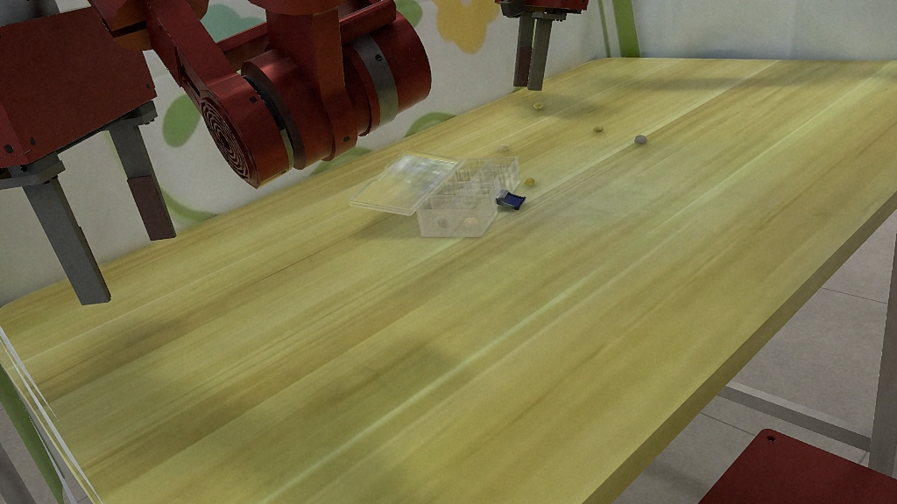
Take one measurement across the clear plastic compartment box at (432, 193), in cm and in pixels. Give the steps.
True span ≈ 16.7 cm
Endpoints: (358, 189), (524, 200)
Apparent span = sqrt((524 - 358)^2 + (200 - 189)^2) = 166 px
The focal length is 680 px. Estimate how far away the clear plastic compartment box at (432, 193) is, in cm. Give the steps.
Depth = focal length * true span / apparent span = 680 * 16.7 / 166 = 68.4 cm
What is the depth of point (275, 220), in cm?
76.3
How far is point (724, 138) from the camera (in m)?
0.749
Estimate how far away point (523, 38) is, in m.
0.944
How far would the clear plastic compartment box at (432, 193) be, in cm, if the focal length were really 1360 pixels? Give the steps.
Depth = focal length * true span / apparent span = 1360 * 16.7 / 166 = 136.8 cm
